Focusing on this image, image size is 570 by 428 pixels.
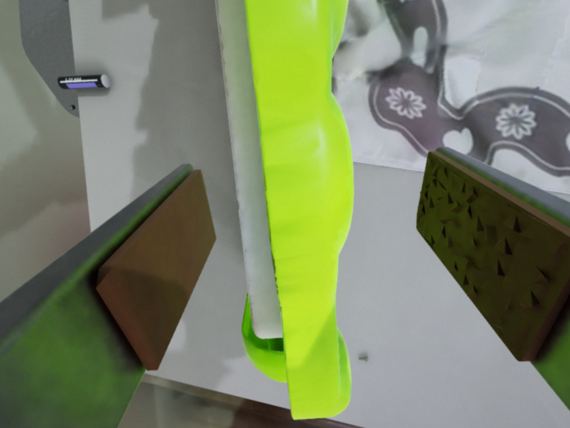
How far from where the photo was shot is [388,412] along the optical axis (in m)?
0.282

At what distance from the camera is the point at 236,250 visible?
26.4 centimetres

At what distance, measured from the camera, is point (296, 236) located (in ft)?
0.222

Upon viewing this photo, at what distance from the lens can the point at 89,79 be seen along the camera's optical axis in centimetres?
23.4

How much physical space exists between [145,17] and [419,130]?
229 millimetres

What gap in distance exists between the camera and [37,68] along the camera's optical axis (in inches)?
27.50

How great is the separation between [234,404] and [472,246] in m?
1.504

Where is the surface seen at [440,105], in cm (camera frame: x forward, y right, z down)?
(20.0, 11.1, -7.7)

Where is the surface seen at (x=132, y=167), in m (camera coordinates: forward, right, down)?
(0.260, -0.140, -0.043)

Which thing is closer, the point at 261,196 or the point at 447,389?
the point at 261,196

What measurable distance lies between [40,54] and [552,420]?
110.1 cm

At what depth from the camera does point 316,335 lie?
86 mm

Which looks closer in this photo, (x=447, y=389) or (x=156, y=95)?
(x=156, y=95)

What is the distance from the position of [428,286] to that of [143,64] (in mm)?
302

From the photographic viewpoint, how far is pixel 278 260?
0.230 ft

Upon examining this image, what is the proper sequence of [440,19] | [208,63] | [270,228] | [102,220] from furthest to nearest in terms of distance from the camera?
[102,220]
[208,63]
[440,19]
[270,228]

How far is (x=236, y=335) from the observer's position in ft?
0.953
